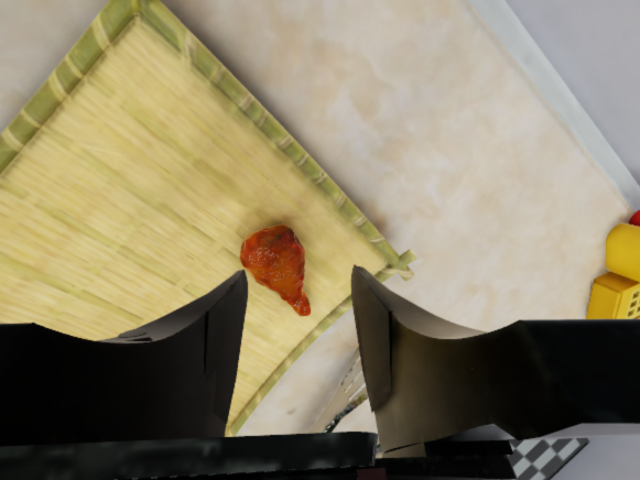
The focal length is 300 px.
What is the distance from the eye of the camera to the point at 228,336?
11.8 cm

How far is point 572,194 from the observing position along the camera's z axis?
285 mm

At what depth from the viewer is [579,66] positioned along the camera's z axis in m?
0.241

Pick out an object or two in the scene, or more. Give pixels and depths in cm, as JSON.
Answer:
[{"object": "orange brown chicken drumstick", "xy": [262, 255], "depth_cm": 17.7}]

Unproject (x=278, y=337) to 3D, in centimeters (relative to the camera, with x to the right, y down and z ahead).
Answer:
(-3.2, 7.5, 22.9)

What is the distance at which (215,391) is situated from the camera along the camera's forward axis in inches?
4.08

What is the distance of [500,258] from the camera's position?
285mm

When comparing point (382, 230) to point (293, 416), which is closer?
point (382, 230)

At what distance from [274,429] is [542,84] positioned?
1.254 ft

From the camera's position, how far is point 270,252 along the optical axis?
17.7 cm

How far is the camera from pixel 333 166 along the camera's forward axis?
8.07 inches

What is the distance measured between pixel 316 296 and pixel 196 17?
7.12 inches

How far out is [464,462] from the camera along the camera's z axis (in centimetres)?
6.9

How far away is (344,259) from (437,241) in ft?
0.307

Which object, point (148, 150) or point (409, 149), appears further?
point (409, 149)

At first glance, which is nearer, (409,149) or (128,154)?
(128,154)

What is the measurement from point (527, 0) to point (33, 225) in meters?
0.344

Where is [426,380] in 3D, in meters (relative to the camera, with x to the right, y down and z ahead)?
(0.025, 0.033, 0.069)
